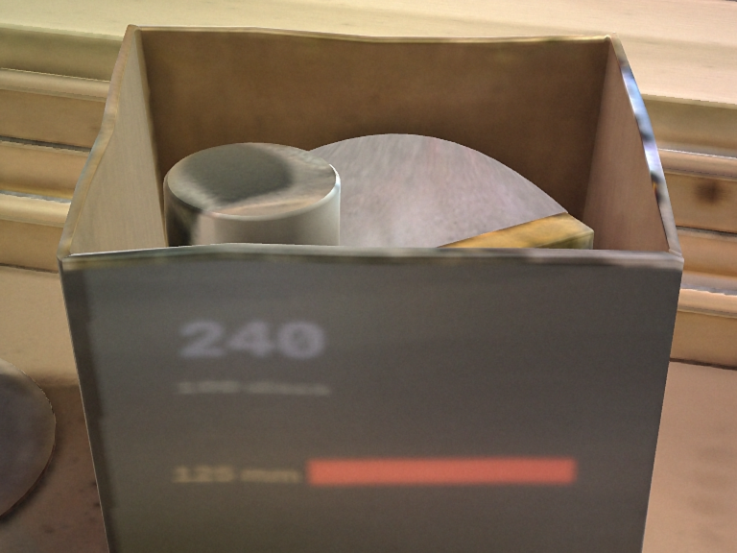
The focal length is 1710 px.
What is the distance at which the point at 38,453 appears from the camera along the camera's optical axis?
0.48 metres

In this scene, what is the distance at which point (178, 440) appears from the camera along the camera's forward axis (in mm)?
371

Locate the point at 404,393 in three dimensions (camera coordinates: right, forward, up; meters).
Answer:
(0.008, 0.366, -0.025)

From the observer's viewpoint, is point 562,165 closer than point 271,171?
No

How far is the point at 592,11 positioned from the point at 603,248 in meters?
0.17

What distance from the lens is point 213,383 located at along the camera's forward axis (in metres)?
0.36

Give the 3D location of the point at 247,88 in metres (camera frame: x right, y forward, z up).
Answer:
(-0.033, 0.470, 0.052)

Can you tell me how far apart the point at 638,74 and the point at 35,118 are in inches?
7.91

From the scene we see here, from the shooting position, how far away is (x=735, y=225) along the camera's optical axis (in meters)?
0.53

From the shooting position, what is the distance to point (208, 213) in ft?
1.28

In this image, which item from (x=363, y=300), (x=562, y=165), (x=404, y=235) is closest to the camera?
(x=363, y=300)

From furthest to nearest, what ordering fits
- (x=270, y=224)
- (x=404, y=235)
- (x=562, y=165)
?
(x=562, y=165) > (x=404, y=235) > (x=270, y=224)

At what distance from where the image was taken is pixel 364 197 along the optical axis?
440 mm

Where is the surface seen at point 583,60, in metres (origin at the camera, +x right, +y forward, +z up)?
(0.059, 0.466, 0.059)

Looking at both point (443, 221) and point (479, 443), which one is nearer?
point (479, 443)

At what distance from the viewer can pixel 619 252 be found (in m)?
0.35

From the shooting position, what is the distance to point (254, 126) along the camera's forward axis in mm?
476

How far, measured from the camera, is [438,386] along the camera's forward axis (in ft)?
1.20

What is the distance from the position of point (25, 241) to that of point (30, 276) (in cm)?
1.2

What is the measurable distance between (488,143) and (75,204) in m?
0.15

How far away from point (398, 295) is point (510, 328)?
0.03 m

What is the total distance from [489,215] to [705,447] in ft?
0.37

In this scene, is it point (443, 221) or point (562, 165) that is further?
point (562, 165)
